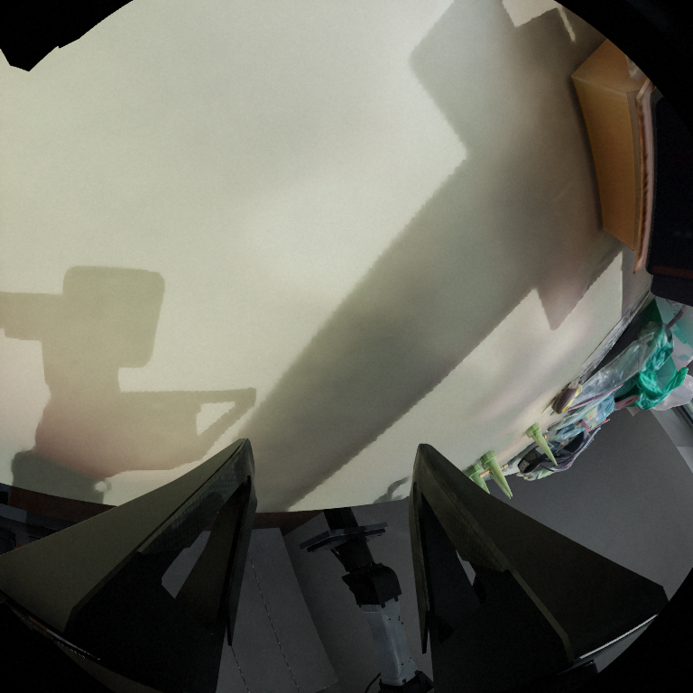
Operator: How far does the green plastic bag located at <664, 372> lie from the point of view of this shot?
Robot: 15.0 in
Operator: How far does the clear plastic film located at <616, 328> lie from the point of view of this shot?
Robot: 15.2 in
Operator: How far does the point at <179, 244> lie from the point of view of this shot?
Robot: 4.3 in
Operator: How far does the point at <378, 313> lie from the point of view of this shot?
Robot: 6.9 in
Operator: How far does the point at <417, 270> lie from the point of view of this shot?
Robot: 6.4 in
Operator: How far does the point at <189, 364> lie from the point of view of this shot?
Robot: 6.0 in
